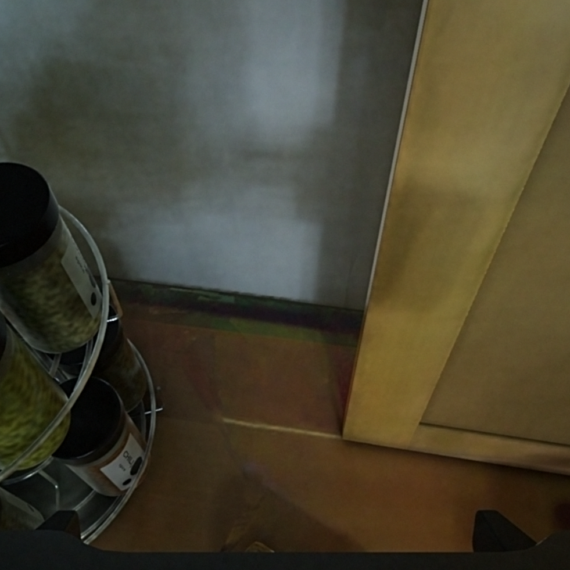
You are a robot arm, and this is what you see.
[request] What is the distance between the camera and point (398, 298)? Round it. Reply in plain English.
[reply] 26cm from the camera.
[request] What's the camera depth reading for point (517, 430)? Round it. Reply in plain English.
[reply] 35cm or so.
[request] Given point (83, 294) and point (510, 374), return the one farther from the camera. Reply in plain English.
[reply] The more distant is point (510, 374).
[request] Please estimate how far point (517, 430) lies from point (530, 230). Round it. Reply in plain English.
[reply] Somewhere around 18cm.
[request] In this picture, how far from the camera is point (9, 498)? Round it. Reply in plain English.
[reply] Somewhere near 31cm.
[request] Camera distance of point (528, 373)? Round it. Reply in plain English.
[reply] 30cm, roughly.
[request] Point (530, 230) is how far from the camera? Round it. Reply in plain English.
[reply] 22cm from the camera.
[request] Give me the direct distance from point (510, 374) to point (83, 294). Round it. Reply in plain English.
[reply] Roughly 22cm.
